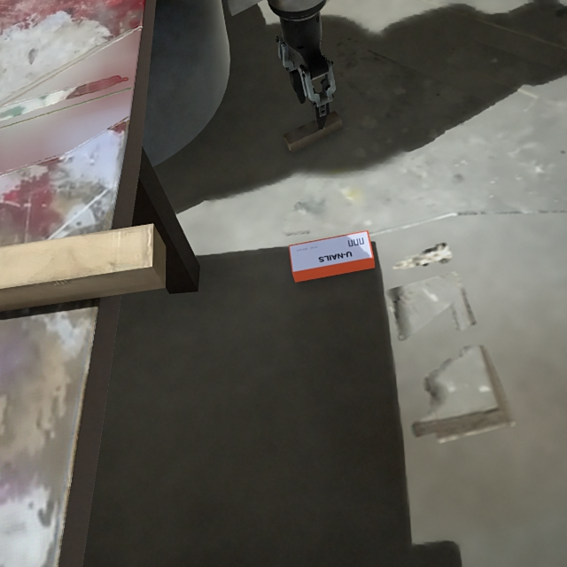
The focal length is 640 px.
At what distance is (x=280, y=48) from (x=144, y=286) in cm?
62.0

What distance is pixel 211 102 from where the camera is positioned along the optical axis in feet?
2.889

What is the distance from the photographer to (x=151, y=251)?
11.58 inches

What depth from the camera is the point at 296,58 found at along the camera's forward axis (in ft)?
2.661

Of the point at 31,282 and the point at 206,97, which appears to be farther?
the point at 206,97

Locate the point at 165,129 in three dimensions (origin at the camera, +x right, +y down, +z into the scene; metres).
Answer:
(-0.154, -0.200, 0.830)

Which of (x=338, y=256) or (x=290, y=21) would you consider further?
(x=338, y=256)

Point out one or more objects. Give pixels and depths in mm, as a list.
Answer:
- rectangular block [313, 132]: 920 mm
- tan wooden strip [47, 278]: 294 mm

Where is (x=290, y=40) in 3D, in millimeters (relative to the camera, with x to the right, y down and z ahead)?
(8, -293, 769)

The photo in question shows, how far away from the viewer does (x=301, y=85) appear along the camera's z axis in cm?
89.2

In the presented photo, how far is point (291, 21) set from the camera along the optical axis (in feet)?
2.441

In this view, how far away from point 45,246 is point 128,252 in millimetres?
42

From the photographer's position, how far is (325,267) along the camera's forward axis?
0.802 m

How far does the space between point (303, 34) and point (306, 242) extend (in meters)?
0.252

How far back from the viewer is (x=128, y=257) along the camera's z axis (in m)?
0.294

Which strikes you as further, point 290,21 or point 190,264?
point 190,264

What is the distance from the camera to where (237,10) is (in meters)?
0.694

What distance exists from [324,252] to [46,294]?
0.537 metres
